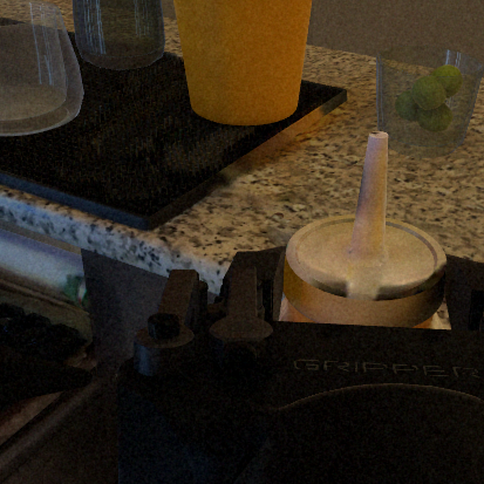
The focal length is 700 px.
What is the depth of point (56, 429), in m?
0.71
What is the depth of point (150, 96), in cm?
63.2
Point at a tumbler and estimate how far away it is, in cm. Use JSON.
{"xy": [133, 22], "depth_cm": 66.1}
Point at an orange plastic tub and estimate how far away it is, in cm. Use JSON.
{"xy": [264, 18], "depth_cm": 52.8}
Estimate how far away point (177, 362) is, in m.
0.12
